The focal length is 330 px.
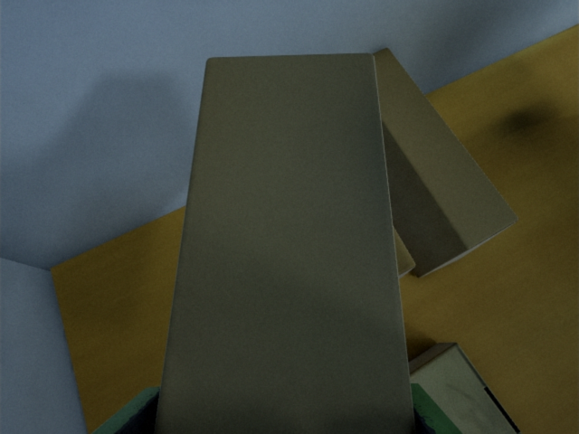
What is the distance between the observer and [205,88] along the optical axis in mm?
118

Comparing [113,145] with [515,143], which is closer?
[113,145]

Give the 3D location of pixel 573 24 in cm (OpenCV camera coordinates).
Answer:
(41.4, -28.0, 48.2)

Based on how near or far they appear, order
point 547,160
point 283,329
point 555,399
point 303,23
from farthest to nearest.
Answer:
point 547,160, point 555,399, point 303,23, point 283,329

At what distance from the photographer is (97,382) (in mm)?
341

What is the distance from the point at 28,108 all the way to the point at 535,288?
478 mm

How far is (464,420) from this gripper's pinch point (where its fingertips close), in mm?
247

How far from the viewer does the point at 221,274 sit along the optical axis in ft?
0.302

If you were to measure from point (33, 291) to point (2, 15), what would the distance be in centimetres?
29.2

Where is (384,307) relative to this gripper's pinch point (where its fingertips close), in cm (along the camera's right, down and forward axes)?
(2.7, -3.7, -1.8)

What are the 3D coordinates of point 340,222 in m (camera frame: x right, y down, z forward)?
(0.015, 0.002, 0.097)

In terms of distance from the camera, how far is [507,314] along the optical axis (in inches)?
13.58

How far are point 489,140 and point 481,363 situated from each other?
266 mm

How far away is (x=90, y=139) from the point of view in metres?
0.262

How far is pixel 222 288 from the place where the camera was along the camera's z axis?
0.091 meters

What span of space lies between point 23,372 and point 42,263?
0.124m

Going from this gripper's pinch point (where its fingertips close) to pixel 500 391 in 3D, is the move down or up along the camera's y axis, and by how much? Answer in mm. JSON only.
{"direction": "down", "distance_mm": 108}

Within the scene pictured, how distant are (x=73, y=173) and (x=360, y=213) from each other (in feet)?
0.916

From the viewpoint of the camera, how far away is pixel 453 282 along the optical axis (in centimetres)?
35.9

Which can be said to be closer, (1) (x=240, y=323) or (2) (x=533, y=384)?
(1) (x=240, y=323)

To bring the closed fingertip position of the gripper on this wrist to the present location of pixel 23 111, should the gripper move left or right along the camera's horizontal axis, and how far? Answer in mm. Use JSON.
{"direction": "left", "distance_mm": 173}

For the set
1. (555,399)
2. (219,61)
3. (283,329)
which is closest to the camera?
(283,329)

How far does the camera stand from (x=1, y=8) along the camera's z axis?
168mm

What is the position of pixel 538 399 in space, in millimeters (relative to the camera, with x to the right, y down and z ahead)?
(239, 175, 317)

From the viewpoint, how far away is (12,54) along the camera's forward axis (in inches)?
7.37

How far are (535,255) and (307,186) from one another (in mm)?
377

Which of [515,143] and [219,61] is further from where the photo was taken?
[515,143]
